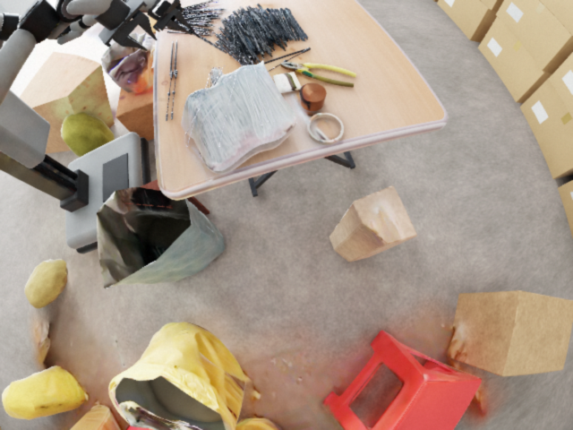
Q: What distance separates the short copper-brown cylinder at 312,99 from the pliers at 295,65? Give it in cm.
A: 15.1 cm
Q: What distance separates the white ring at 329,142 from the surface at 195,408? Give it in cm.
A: 94.8 cm
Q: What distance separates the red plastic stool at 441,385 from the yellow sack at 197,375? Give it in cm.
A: 67.4 cm
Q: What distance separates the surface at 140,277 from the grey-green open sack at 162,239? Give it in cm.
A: 24.0 cm
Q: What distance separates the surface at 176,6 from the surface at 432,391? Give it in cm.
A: 120.8 cm
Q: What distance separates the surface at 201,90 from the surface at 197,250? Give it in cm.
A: 53.0 cm
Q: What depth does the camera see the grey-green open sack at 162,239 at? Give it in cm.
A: 92.6 cm
